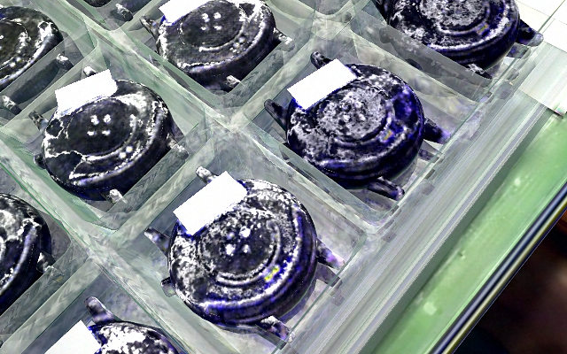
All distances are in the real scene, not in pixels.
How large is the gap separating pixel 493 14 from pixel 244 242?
11.3 cm

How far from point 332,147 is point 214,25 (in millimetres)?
65

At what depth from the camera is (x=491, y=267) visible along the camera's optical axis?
18.1 centimetres

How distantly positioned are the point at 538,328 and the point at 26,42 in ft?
2.241

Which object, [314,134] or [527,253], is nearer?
[314,134]

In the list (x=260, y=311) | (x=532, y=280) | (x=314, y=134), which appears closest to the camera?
(x=260, y=311)

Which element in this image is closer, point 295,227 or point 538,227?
point 295,227

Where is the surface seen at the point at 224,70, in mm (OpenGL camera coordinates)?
(-20, 37, -170)

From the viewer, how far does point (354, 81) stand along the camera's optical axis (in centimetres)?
16.1

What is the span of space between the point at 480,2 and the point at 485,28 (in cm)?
1.1

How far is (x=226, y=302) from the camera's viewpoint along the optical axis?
0.135 meters

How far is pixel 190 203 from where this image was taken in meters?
0.149

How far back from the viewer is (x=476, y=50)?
0.532ft

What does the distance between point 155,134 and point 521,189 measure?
0.456 feet

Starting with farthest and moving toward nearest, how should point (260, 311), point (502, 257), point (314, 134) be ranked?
1. point (502, 257)
2. point (314, 134)
3. point (260, 311)

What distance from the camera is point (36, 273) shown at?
0.488ft

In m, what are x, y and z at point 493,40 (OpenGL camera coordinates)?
(0.069, 0.045, -0.163)

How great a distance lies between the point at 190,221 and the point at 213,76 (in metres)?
0.054

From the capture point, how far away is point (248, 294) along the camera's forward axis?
0.445ft

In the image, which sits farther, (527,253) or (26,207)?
(527,253)

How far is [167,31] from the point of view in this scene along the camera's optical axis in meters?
0.179

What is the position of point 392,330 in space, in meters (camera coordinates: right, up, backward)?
(0.039, -0.054, -0.176)

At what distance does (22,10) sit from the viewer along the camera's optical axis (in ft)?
0.630
